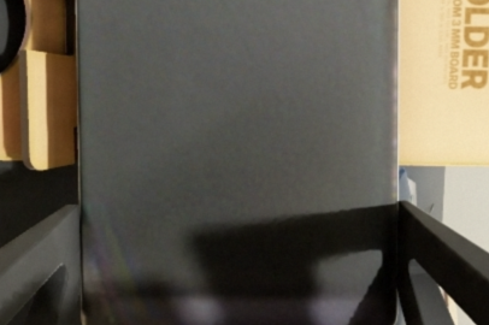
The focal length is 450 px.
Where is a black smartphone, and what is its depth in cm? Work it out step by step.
Location: (284, 71)
Opposite edges: (77, 69), (398, 69)
Apparent size = 398 − 77 = 321 px
True size ≈ 7.7 cm
Depth = focal length × true size ÷ apparent size = 450 × 7.7 ÷ 321 = 10.8 cm
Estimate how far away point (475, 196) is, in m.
1.24
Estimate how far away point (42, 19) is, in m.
0.14
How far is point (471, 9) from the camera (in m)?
0.14
